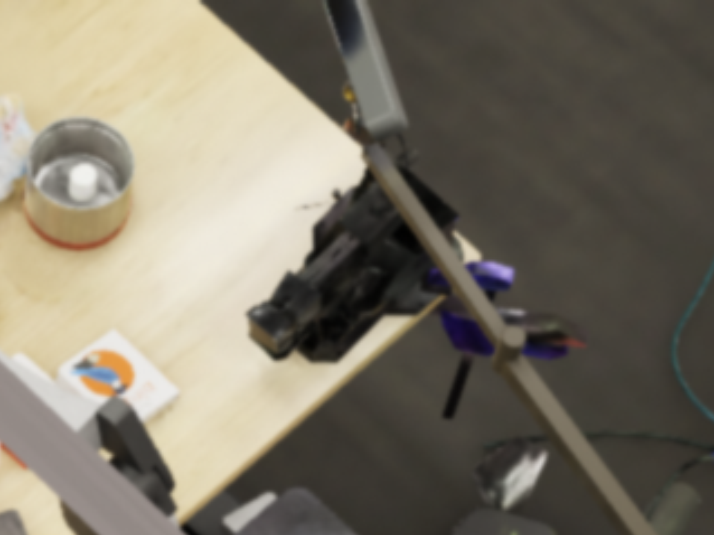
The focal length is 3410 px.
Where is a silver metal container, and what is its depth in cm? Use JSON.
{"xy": [113, 186], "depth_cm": 365.3}
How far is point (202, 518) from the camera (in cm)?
432.0
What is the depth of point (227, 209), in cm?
367.6
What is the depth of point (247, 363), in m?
3.596
